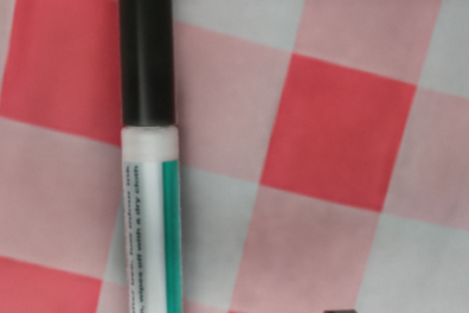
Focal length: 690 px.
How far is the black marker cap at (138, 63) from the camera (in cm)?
18.5
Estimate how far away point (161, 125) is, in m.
0.191
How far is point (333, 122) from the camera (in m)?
0.211
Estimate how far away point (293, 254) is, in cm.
21.8
